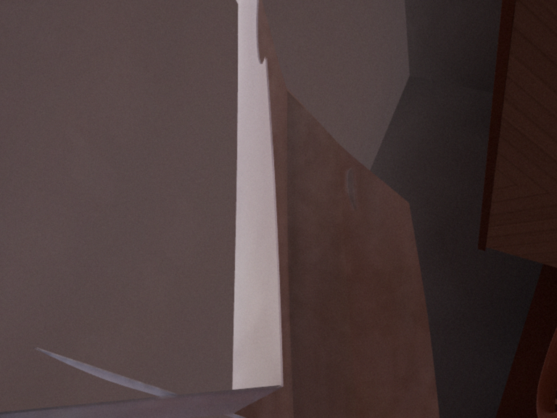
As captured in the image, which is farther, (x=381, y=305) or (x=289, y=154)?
(x=381, y=305)

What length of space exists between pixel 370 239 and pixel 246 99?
249mm

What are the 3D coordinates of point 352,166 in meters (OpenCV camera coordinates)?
(0.043, -0.025, 0.437)

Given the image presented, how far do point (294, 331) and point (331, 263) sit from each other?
0.198 ft

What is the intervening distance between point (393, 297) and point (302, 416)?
0.14 meters

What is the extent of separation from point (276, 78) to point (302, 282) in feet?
0.31

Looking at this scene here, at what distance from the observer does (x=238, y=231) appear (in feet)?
0.69

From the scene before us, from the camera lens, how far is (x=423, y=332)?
47.6 cm

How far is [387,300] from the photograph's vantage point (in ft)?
1.44

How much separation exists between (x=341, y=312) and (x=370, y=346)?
36 mm

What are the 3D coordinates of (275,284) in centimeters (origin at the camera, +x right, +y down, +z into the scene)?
(-0.1, 1.5, 14.8)

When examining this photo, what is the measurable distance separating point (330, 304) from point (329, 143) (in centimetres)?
9.1

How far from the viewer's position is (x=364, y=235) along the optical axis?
430 millimetres

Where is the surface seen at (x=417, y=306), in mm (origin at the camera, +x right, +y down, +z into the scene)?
(88, 62, 477)

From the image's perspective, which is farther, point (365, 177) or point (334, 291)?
point (365, 177)

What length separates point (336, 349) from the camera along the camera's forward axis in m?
0.37

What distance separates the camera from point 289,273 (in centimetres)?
33.6

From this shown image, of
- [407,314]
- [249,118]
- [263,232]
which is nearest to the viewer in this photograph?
[263,232]

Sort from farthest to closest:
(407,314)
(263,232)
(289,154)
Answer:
(407,314), (289,154), (263,232)

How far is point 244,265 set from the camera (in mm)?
192

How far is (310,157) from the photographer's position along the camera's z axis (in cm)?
37.9

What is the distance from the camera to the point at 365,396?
0.39m

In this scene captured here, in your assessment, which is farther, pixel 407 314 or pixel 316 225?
pixel 407 314
